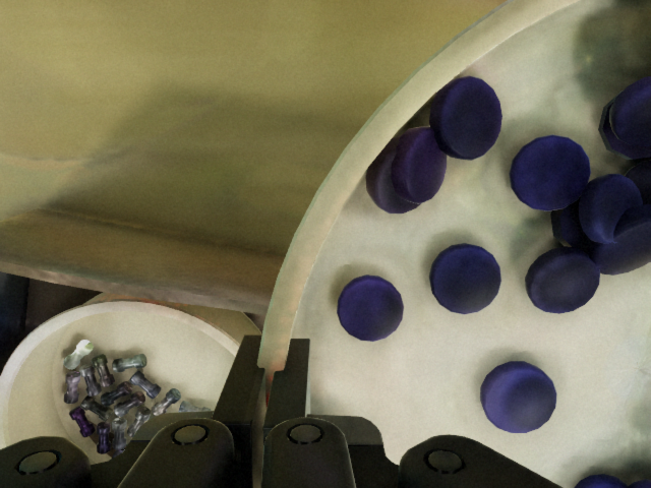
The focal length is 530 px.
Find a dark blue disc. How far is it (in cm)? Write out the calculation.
Location: (517, 400)
Edge pixels: (480, 397), (556, 397)
Span in the image = 556 − 480 = 76 px
Physical span ≈ 1.8 cm
Distance = focal length × physical span / span in the image = 530 × 1.8 / 76 = 12.6 cm
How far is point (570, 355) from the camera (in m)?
0.128
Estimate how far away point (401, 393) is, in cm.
13.0
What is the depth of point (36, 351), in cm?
22.3
